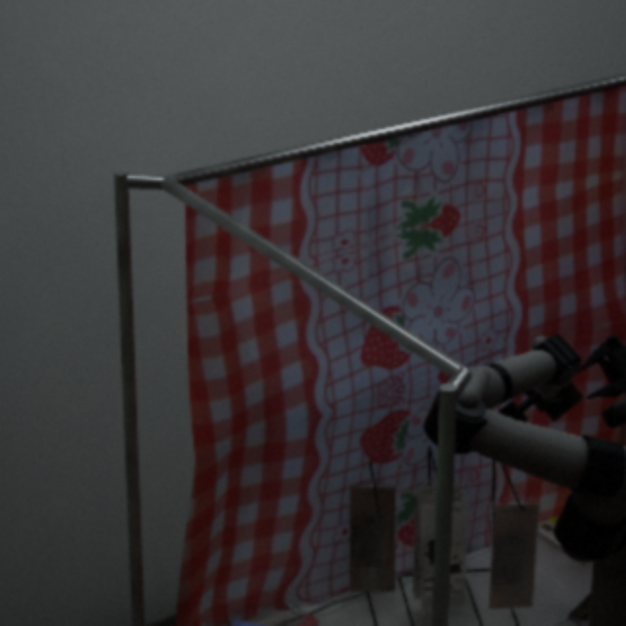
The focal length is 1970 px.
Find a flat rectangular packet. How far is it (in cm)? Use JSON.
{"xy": [380, 552], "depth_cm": 356.3}
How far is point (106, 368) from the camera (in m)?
4.40
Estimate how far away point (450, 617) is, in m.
3.61
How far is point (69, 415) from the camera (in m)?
4.38
